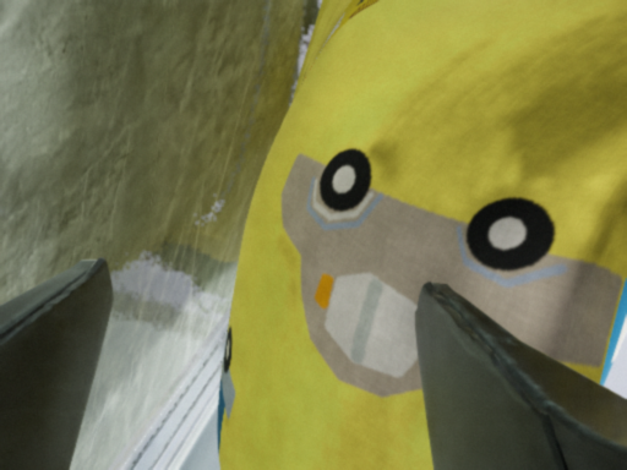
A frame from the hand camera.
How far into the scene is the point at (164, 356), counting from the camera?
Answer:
43.3cm
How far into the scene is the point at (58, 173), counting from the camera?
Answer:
24.4cm
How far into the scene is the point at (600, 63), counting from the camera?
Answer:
14.7cm
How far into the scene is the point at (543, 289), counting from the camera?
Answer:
16.2cm
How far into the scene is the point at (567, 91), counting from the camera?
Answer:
15.0cm
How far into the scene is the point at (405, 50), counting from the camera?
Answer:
18.7cm
